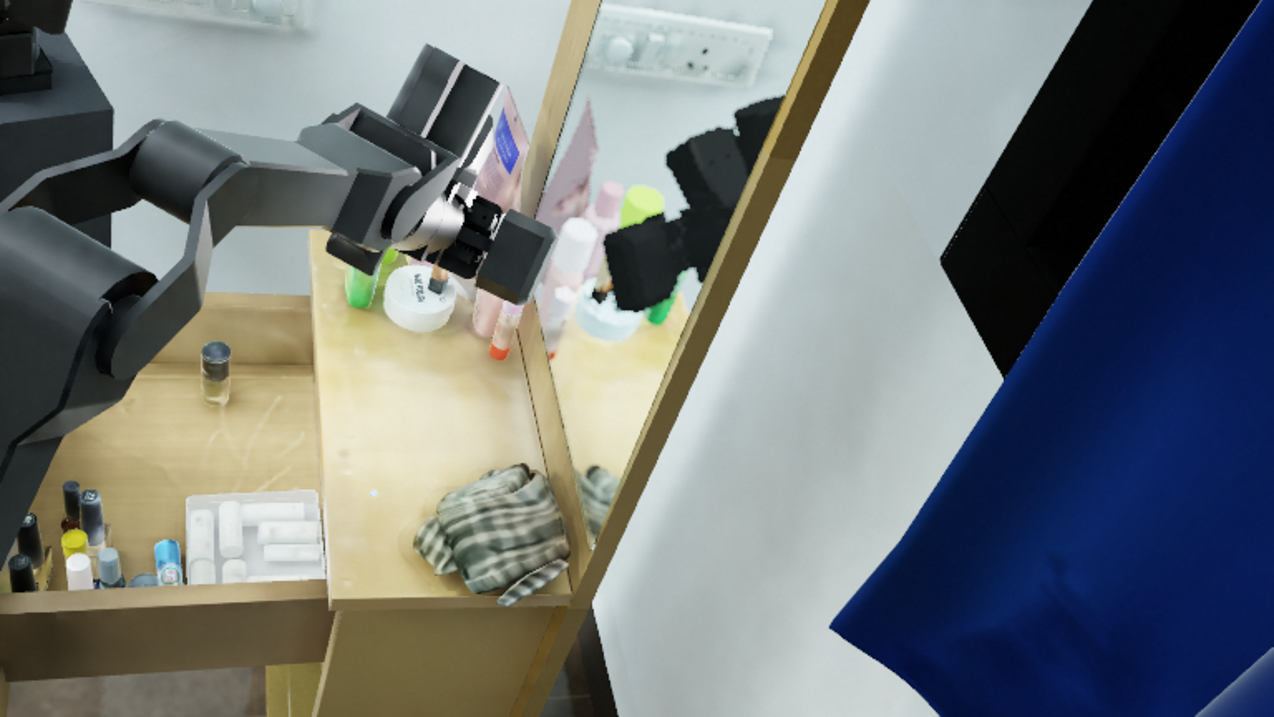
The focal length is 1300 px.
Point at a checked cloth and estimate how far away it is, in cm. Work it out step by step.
Location: (520, 528)
Edges: (435, 575), (557, 502)
Apparent span = √((557 − 435)² + (575 − 502)²) = 142 px
Real span ≈ 10.3 cm
Distance from the camera = focal length × real span / apparent span = 1300 × 10.3 / 142 = 94.3 cm
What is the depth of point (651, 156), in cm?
83.1
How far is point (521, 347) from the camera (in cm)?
110.4
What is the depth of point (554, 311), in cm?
101.4
